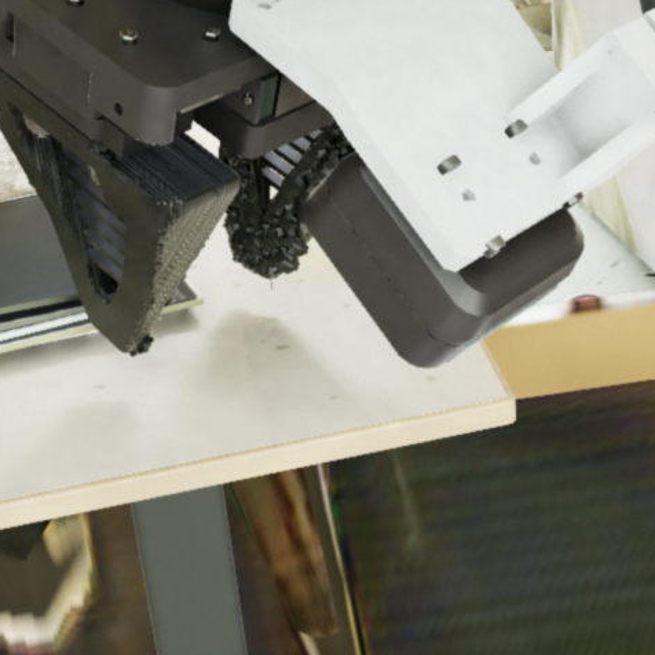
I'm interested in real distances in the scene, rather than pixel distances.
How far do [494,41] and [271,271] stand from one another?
0.382 ft

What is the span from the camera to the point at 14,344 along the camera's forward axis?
1.281ft

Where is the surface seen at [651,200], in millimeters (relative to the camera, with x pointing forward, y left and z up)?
(420, -88, 35)

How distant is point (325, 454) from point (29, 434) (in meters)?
0.071

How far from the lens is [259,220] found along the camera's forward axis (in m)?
0.394

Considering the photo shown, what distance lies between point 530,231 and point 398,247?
0.028 metres

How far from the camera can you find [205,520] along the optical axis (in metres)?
0.664

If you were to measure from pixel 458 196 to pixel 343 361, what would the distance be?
0.105 m

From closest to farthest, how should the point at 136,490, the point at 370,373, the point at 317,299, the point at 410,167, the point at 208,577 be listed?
the point at 410,167 < the point at 136,490 < the point at 370,373 < the point at 317,299 < the point at 208,577

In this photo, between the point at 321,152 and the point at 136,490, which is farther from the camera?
the point at 321,152

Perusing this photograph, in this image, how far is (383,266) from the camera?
0.284m

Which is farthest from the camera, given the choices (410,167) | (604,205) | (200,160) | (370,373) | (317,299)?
(604,205)

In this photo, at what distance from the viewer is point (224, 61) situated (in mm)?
290

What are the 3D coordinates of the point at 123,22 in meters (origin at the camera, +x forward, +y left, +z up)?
(0.294, 0.039, 0.058)

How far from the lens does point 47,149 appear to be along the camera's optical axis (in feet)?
1.119

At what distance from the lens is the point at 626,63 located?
0.279m

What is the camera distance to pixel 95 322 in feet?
1.218

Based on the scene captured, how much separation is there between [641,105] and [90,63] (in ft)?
0.337

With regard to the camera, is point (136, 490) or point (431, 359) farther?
point (136, 490)

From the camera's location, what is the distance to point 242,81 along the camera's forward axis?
0.967ft

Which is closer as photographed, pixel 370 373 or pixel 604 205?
pixel 370 373

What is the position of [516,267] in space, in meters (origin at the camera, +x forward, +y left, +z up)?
(0.285, -0.035, 0.011)

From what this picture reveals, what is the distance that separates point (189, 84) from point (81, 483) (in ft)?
0.334
